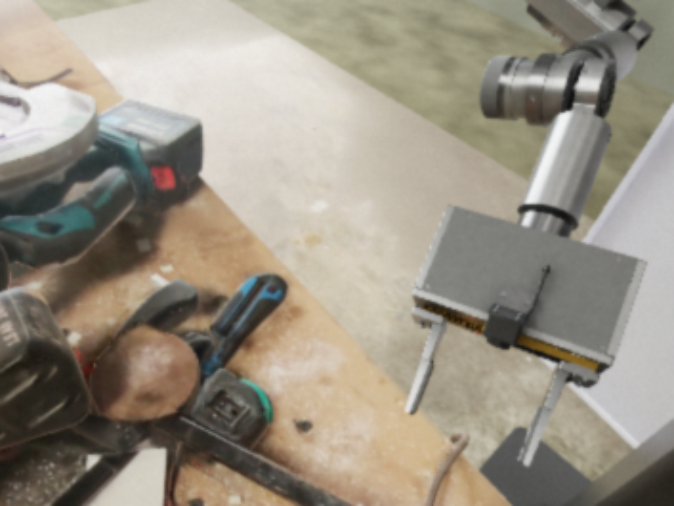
Distance of the spot at 497,312 relative to the teal circular saw located at 2,165?
38 centimetres

Which has the larger depth value, the spot at 21,104 or the spot at 497,312?
The spot at 21,104

What's the z-distance of the teal circular saw located at 2,165 from the camera?
41 centimetres

Of the spot at 594,281 and the spot at 226,314, which sits deeper in the scene?
The spot at 226,314

Could you estimate how far the spot at 37,245 is from the camera?
44 centimetres

Give the depth of the spot at 667,501 relative to the camera.
74 centimetres

In this picture, how far from the camera is the spot at 235,350?
50 centimetres

